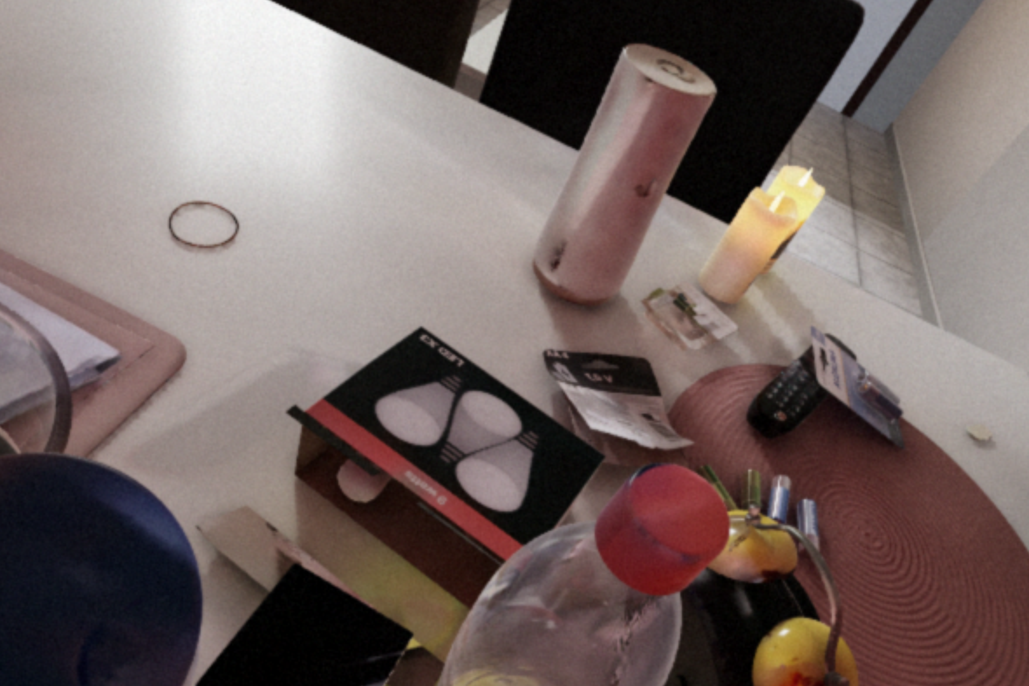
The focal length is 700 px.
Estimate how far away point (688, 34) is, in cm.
110.1
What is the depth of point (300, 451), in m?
0.42
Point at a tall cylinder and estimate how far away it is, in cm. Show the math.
Pixel: (626, 182)
Edge pixels: (559, 296), (677, 55)
Span in pixels = sqrt((677 - 559)^2 + (296 - 55)^2) = 268 px
Actual span ≈ 21.4 cm
Depth = focal length * actual span / span in pixels = 700 * 21.4 / 268 = 55.9 cm
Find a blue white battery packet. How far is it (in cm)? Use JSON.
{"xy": [832, 384], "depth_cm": 64.2}
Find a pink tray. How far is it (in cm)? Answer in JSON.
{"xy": [159, 358], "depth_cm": 45.3}
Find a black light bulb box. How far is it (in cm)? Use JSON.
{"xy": [475, 498], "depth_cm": 38.9}
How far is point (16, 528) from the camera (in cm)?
18.9
